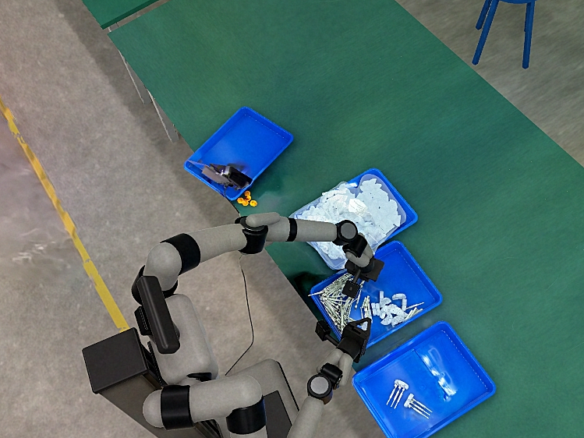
[request] Give me the range from the camera to pixel [389, 336]. Give it in m.
[reply] 1.99
[request] Check: the blue tray at pixel [428, 377] nearer than 0.8 m to camera?
[reply] no
[request] Depth to pixel [190, 107], please. Give it in m.
[reply] 2.50
[request] Is pixel [480, 188] less than 5 m from the camera?
[reply] yes
[request] What's the depth to pixel [397, 109] in m?
[reply] 2.39
